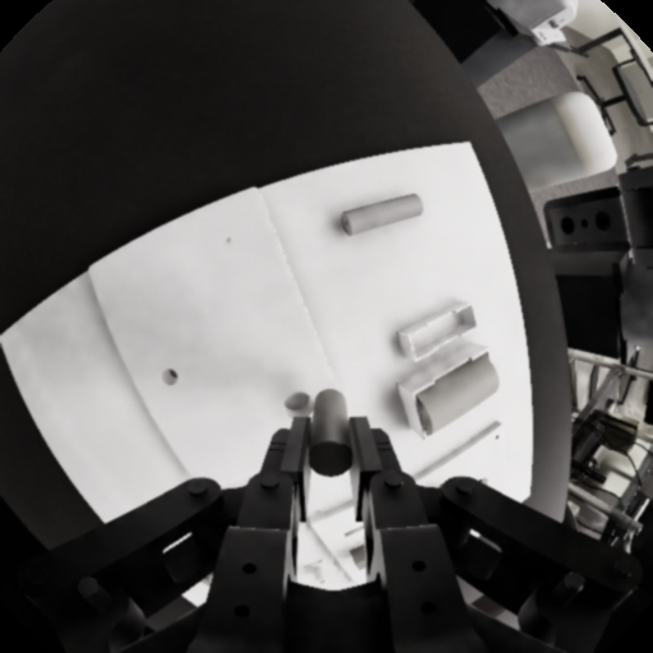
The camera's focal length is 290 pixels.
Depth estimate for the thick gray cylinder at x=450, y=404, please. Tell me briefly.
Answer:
The depth is 6.4 in.
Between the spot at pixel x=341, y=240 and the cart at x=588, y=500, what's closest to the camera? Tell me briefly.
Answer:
The spot at pixel x=341, y=240, it seems.
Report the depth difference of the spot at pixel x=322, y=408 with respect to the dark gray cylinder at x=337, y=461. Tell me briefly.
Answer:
1.0 in farther.
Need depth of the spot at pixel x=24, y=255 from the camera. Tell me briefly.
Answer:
4.8 in or so.
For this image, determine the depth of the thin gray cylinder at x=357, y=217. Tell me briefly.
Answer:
It's roughly 6.0 in from the lens.
